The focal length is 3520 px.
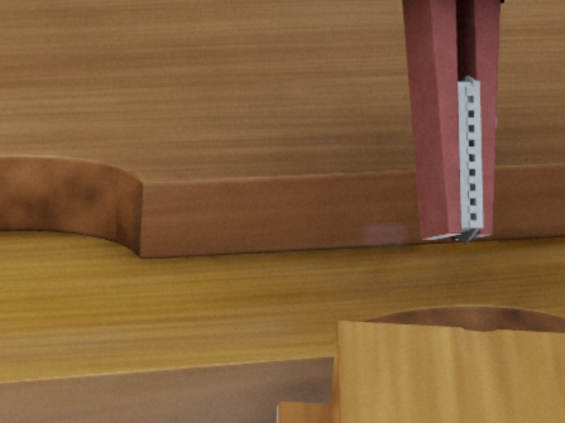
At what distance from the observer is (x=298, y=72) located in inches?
44.86

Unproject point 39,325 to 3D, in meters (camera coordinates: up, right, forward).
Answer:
(-0.032, -0.068, 0.987)

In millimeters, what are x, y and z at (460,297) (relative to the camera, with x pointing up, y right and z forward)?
(-25, 52, 1026)

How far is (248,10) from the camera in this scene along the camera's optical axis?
1202mm

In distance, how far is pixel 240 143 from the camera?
1069mm

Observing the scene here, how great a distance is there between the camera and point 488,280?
3.413 feet

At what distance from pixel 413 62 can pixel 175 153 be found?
115 mm

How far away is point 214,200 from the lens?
1.04 meters

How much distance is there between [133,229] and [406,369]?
0.16 m

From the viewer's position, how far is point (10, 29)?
1.17 m

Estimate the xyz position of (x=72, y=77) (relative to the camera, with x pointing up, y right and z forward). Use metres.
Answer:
(0.043, -0.067, 1.121)

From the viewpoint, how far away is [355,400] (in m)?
0.89

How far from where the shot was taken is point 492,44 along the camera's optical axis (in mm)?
960

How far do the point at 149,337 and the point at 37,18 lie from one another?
0.23 metres

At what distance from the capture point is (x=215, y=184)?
3.405 feet

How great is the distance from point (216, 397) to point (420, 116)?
96 millimetres
